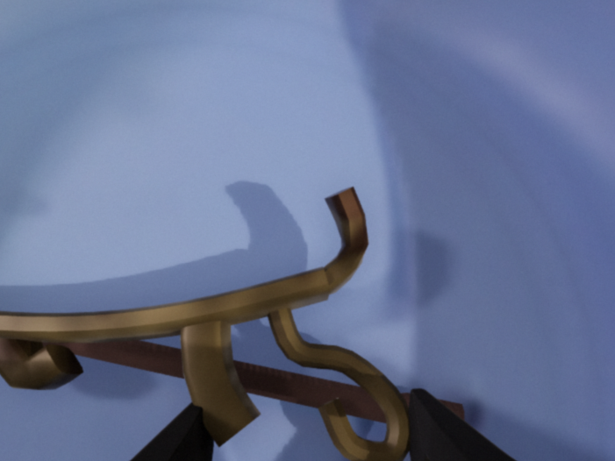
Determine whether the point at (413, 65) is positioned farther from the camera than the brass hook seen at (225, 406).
yep

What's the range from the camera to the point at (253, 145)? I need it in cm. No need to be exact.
Depth: 14 cm.

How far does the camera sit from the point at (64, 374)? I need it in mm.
About 104 mm from the camera.

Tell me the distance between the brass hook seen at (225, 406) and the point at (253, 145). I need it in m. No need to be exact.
That's roughly 0.08 m.

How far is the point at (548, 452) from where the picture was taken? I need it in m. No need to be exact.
0.12 m or so.

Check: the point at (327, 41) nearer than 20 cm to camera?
yep

